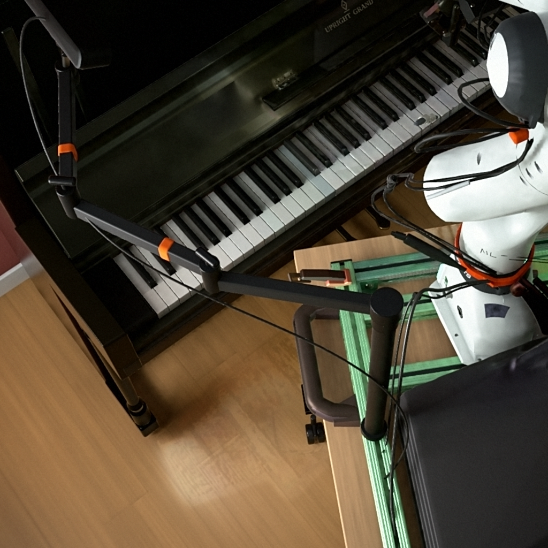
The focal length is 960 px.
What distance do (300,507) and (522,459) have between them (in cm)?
98.5

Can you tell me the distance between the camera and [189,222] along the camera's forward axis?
5.811ft

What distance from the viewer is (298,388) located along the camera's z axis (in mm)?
2403

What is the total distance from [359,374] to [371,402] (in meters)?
0.18

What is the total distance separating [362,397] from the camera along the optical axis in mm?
1556

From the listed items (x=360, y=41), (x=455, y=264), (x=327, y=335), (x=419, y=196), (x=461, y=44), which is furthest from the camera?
(x=419, y=196)

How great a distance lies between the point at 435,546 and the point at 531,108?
0.69 m

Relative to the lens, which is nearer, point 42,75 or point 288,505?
point 42,75

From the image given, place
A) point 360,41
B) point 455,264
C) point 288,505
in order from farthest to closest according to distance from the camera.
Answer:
point 288,505
point 360,41
point 455,264

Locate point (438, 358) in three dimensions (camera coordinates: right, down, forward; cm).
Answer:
(27.6, 14.2, 162.1)

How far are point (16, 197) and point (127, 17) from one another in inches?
14.28

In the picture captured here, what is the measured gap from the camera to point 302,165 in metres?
1.81

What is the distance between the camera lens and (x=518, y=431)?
1.39 m

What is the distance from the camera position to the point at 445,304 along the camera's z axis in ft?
5.30

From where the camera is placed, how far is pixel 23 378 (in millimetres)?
2455

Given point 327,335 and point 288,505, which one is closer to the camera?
point 327,335

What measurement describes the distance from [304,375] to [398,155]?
0.50 meters

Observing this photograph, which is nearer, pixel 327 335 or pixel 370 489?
pixel 370 489

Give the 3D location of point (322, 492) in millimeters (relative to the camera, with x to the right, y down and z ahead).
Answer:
(115, 517, 2282)

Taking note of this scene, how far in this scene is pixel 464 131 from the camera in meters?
1.05

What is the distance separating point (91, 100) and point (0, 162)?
19.9 cm

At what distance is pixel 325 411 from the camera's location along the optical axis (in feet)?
5.09

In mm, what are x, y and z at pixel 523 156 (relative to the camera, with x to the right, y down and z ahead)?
(281, -133, 1087)
